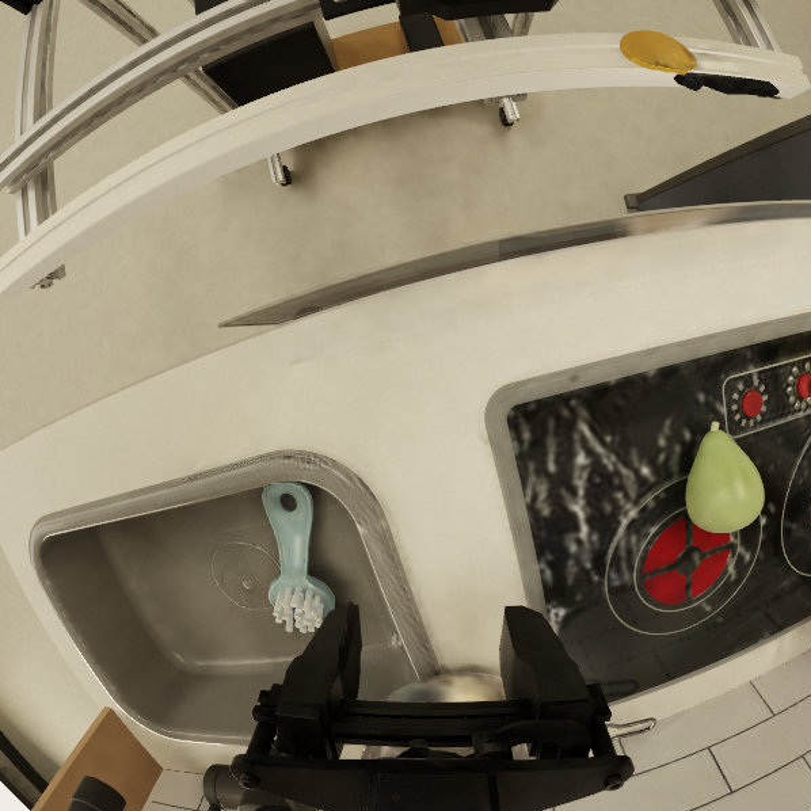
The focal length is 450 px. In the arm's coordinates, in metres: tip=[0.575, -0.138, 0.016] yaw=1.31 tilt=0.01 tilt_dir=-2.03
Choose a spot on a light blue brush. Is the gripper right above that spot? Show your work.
Light blue brush: at (286, 589)
Where the gripper would land: (431, 563)
Gap right in the picture ~ -0.088 m
Gap up in the picture ~ -0.053 m
Picture right, in the arm's axes = (cos(yaw), sin(yaw)) = (cos(1.31), sin(1.31)) = (0.258, 0.966)
Picture up, in the arm's axes = (-sin(yaw), cos(yaw)) = (-0.966, 0.258)
Move = gap right * picture right + gap up * picture up = -0.088 * (0.258, 0.966) + (-0.053) * (-0.966, 0.258) = (0.028, -0.099) m
New position = tip + move = (0.575, -0.138) + (0.028, -0.099) = (0.603, -0.237) m
Length of the move = sqrt(0.028**2 + (-0.099)**2) = 0.103 m
Lined up (within 0.02 m)? 0.103 >= 0.02, so no
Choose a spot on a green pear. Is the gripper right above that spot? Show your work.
Green pear: at (727, 490)
Where the gripper would land: (431, 563)
Gap right in the picture ~ 0.113 m
Gap up in the picture ~ 0.046 m
Picture right, in the arm's axes = (cos(yaw), sin(yaw)) = (cos(1.31), sin(1.31)) = (0.258, 0.966)
Picture up, in the arm's axes = (-sin(yaw), cos(yaw)) = (-0.966, 0.258)
Move = gap right * picture right + gap up * picture up = 0.113 * (0.258, 0.966) + 0.046 * (-0.966, 0.258) = (-0.015, 0.121) m
New position = tip + move = (0.575, -0.138) + (-0.015, 0.121) = (0.560, -0.017) m
Length of the move = sqrt((-0.015)**2 + 0.121**2) = 0.122 m
Lined up (within 0.02 m)? 0.122 >= 0.02, so no
